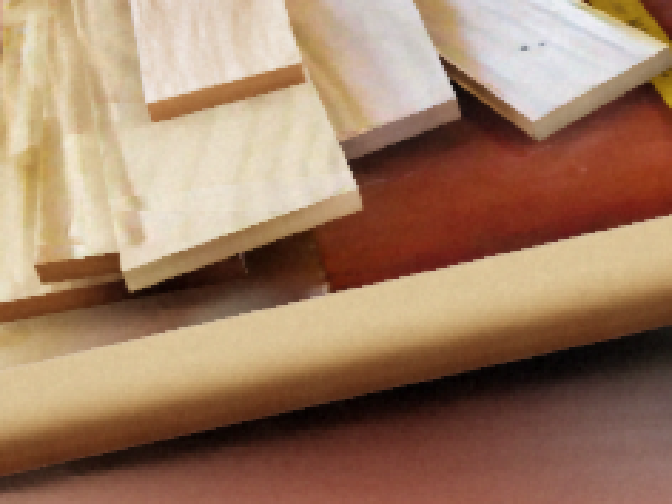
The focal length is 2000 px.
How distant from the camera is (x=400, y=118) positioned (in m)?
0.56

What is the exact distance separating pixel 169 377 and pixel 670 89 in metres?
0.17

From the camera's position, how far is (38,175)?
587 millimetres

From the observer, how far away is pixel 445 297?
1.536 feet

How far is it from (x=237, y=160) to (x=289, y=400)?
3.68 inches

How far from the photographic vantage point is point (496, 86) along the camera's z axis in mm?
570

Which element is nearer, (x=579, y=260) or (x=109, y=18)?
(x=579, y=260)

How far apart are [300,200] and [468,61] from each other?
89mm

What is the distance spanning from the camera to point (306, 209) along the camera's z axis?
52.0cm

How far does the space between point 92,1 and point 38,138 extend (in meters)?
0.06

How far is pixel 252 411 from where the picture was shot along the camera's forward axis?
0.47 meters

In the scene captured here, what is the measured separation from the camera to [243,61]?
57.1 cm

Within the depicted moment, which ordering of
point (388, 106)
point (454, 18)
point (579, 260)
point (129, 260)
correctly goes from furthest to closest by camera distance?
1. point (454, 18)
2. point (388, 106)
3. point (129, 260)
4. point (579, 260)

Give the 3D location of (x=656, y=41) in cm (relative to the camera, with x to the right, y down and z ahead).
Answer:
(9.0, -5.9, 56.6)

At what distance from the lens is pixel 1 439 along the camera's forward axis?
47.8 cm

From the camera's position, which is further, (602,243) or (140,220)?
(140,220)

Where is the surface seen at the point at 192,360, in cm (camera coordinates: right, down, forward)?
(-3.4, 2.6, 47.5)

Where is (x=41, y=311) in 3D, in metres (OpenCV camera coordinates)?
(-0.079, 0.016, 0.542)

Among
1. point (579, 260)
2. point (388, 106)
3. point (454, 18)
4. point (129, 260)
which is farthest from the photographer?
point (454, 18)

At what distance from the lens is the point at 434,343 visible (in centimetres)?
46.5

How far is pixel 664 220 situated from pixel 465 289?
5.0 cm

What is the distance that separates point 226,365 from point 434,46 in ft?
0.53
